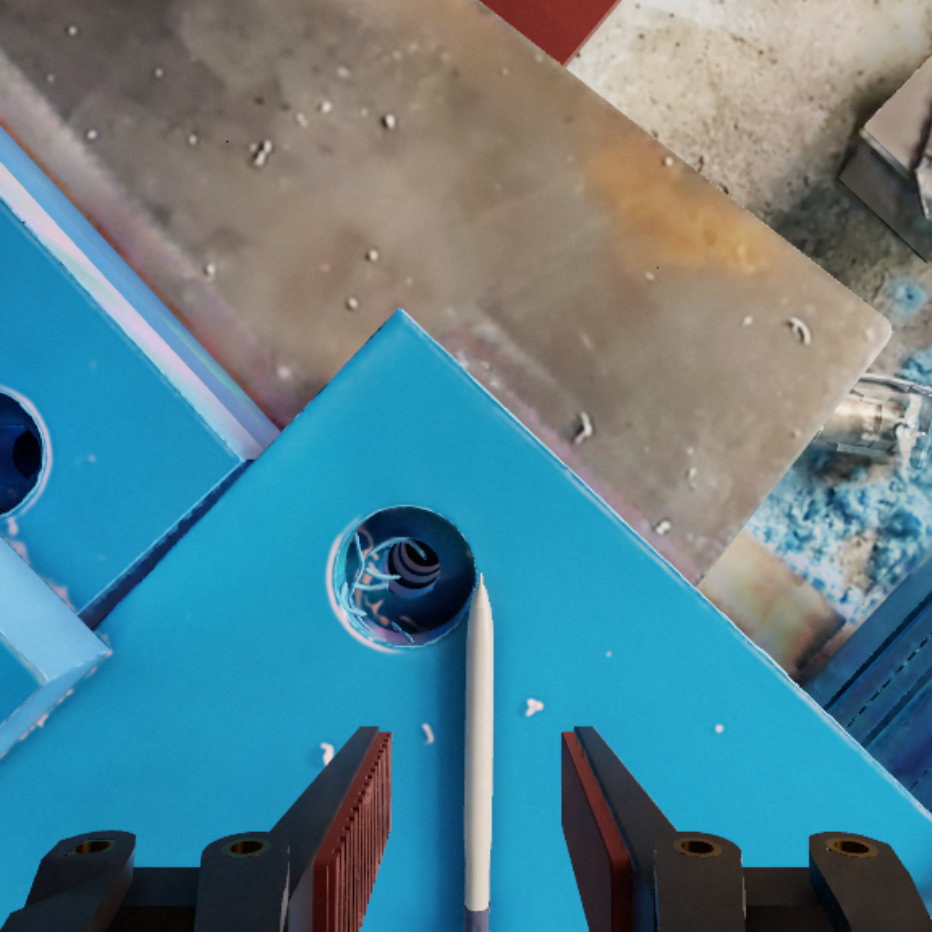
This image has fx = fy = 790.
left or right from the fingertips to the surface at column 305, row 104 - Left
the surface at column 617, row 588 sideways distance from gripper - Right: 4 cm
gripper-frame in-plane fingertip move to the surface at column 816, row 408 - Right: 14 cm and up: 10 cm
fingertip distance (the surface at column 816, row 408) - 22 cm
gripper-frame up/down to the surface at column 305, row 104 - Up: 23 cm
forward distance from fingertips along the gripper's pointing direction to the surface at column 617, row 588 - 5 cm
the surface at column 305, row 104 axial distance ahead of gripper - 13 cm
